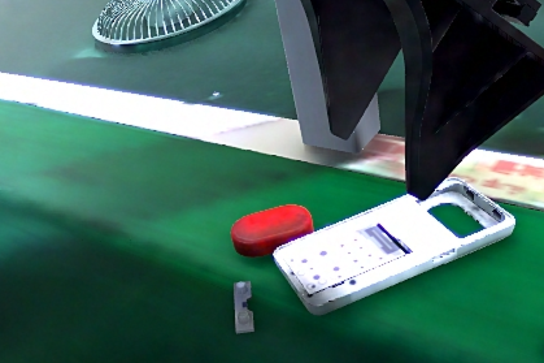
> What distance is the round fan grille from the camera at?
A: 1.100 meters B: 0.752 meters
B
> Figure out the length of the white rectangular casing at pixel (408,221).
A: 0.064 meters B: 0.029 meters C: 0.013 meters D: 0.140 meters
D
> How far does the white rectangular casing at pixel (408,221) lie from the point of view of this shot?
A: 0.257 meters B: 0.382 meters C: 0.568 meters
B
